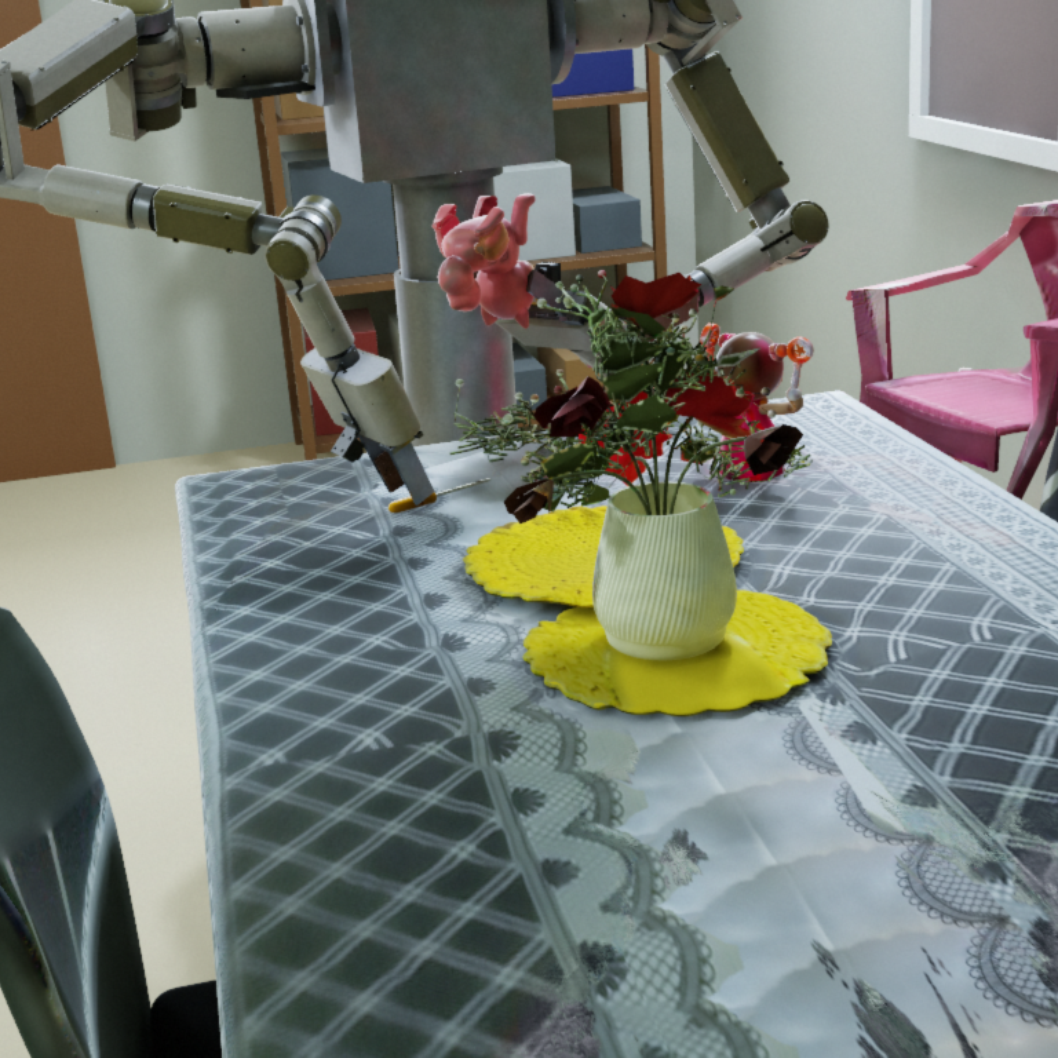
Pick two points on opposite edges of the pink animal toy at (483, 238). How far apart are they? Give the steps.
Actual size ~ 14.0 cm
Opposite edges: (482, 317), (484, 195)
Size in pixels = sqrt((484 - 482)**2 + (317 - 195)**2) = 122 px
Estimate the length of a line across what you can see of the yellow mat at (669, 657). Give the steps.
Actual size ~ 26.3 cm
Opposite edges: (533, 672), (831, 640)
Size in pixels = sqrt((831 - 533)**2 + (672 - 640)**2) = 300 px
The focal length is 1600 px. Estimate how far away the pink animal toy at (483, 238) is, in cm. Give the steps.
Distance = focal length * actual size / size in pixels = 1600 * 14.0 / 122 = 183.6 cm
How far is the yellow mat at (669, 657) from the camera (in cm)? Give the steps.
Distance = focal length * actual size / size in pixels = 1600 * 26.3 / 300 = 140.3 cm
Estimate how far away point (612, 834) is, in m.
1.140
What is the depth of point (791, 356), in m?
1.762
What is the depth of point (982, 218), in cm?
305.9
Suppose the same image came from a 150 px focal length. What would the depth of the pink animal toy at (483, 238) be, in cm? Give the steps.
Distance = focal length * actual size / size in pixels = 150 * 14.0 / 122 = 17.2 cm
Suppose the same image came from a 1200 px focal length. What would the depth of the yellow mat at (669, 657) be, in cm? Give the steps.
Distance = focal length * actual size / size in pixels = 1200 * 26.3 / 300 = 105.2 cm
